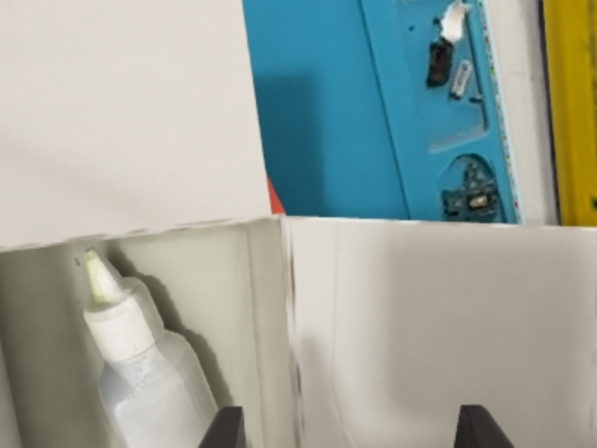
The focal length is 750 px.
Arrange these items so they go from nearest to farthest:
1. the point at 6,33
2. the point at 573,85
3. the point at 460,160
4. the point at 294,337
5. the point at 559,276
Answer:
the point at 6,33, the point at 559,276, the point at 294,337, the point at 573,85, the point at 460,160

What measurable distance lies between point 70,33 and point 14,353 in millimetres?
165

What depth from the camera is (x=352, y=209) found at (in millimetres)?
278

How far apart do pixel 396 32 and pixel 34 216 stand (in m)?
0.15

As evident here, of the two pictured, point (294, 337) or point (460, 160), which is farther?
point (460, 160)

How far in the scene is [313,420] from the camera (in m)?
0.19

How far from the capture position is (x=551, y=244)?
0.511ft

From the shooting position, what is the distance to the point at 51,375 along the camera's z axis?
278 millimetres

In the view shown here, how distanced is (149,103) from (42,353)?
0.507 feet

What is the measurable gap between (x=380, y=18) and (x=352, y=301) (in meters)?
0.12

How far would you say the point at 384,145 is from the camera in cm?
27.1

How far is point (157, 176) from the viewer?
0.521 ft

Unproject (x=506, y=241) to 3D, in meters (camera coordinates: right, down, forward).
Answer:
(0.044, 0.004, 0.158)

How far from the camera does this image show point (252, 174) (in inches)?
6.47

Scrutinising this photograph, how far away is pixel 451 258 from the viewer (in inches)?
6.39

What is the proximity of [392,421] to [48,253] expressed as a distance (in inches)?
5.48

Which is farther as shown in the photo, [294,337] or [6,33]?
[294,337]

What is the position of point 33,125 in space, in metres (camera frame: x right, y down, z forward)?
(-0.052, -0.019, 0.146)

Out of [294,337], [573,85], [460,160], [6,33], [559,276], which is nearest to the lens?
[6,33]

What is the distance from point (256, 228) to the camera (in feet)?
0.75

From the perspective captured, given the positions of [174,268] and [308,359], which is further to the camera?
[174,268]

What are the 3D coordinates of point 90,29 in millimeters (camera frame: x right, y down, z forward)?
(-40, -37, 141)

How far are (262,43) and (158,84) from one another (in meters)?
0.11
